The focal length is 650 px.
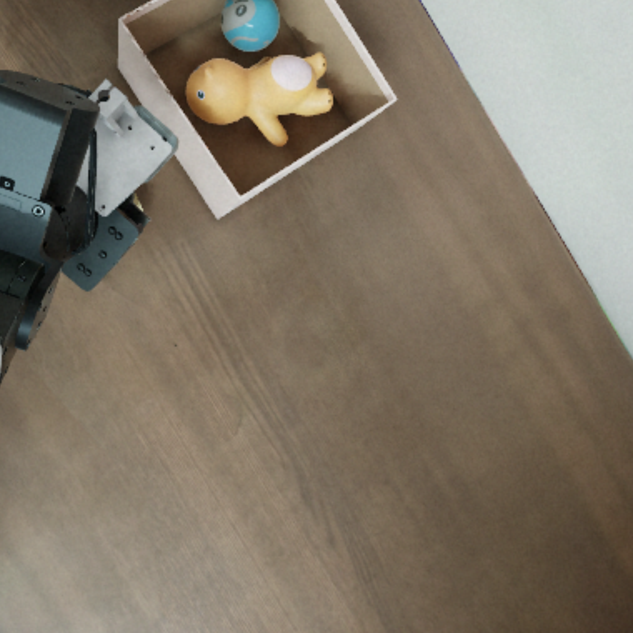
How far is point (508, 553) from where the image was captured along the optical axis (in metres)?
0.741

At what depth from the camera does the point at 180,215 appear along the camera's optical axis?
639mm

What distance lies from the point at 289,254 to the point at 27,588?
398 mm

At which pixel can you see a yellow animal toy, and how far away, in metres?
(272, 84), 0.601 metres

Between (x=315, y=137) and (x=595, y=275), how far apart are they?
35.4 centimetres

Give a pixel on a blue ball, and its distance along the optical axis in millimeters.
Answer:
(249, 24), 609 millimeters

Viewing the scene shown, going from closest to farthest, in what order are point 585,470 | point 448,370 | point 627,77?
point 627,77
point 448,370
point 585,470

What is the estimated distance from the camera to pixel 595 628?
0.771m

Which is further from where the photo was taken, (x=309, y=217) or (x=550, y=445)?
(x=550, y=445)

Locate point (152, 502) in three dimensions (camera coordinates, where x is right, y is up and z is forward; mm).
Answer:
(-158, -176, 625)

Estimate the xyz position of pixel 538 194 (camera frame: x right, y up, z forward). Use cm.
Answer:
(25.1, 14.1, 76.1)

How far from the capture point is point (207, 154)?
0.549m

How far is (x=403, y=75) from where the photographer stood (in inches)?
28.30

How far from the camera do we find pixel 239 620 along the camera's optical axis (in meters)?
0.648

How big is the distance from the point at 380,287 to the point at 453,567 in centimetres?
30.4

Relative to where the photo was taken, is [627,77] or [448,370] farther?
[448,370]

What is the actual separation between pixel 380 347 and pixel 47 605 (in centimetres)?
40.3

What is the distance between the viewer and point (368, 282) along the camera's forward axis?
699 millimetres

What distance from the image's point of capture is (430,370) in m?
0.719
